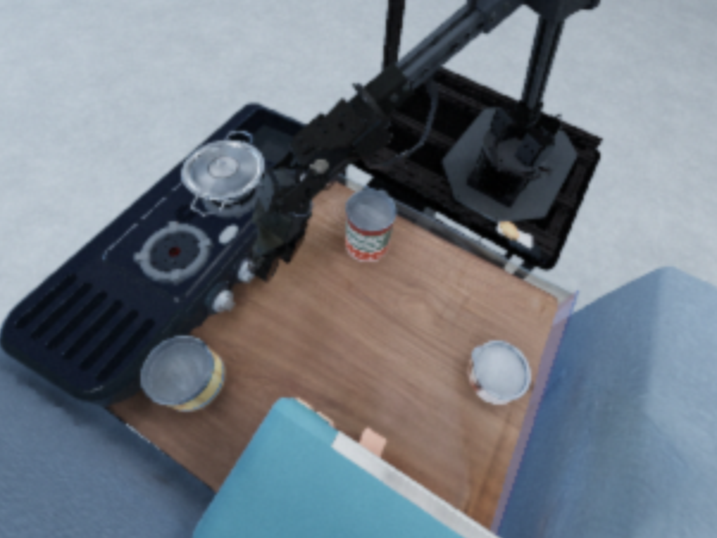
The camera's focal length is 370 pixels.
Depth reading at the teal toy microwave at pixel (313, 486)?
(1) 29 centimeters
(2) 61 centimeters
(1)
What's the range from the camera to the silver cookware at pixel (203, 174)?
(1) 22 centimeters
(2) 48 centimeters
(2)
The tomato sauce can at pixel (360, 241) closer than 40 centimeters to the lens?
(1) Yes
(2) No
(2)
Checking: how far is the spot at (217, 505) from my camera right now?
(1) 7 centimeters
(2) 4 centimeters
(3) 29 centimeters
(4) 14 centimeters
(3)
For the spot at (468, 144) and the spot at (444, 51), how much farther from the camera is the first?
(1) 36 centimeters
(2) 79 centimeters
(1)
which one is more distant the spot at (694, 324) or the spot at (444, 532)
(1) the spot at (694, 324)
(2) the spot at (444, 532)
(1)
Less than 100 centimeters between the lens and the spot at (532, 141)?
(1) Yes
(2) No
(1)
i need the depth for the spot at (122, 263)
(1) 22 centimeters
(2) 48 centimeters
(3) 10 centimeters
(2)
